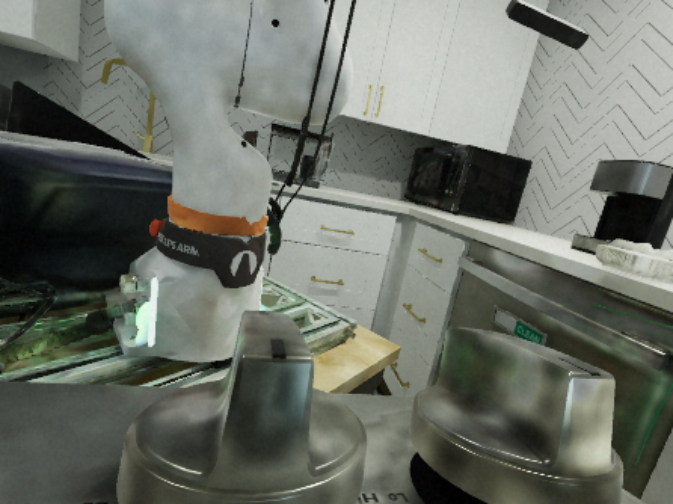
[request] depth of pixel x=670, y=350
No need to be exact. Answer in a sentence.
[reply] Its depth is about 20 inches.
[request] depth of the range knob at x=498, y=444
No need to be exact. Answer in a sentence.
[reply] Its depth is about 3 inches.
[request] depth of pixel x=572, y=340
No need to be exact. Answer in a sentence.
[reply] Its depth is about 27 inches.
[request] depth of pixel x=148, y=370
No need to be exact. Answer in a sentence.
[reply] Its depth is about 15 inches.
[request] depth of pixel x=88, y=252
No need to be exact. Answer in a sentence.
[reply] Its depth is about 17 inches.
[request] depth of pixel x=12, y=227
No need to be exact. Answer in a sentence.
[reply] Its depth is about 14 inches.
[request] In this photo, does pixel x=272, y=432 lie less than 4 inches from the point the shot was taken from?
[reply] Yes.
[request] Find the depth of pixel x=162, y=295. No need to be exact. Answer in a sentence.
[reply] Its depth is about 14 inches.
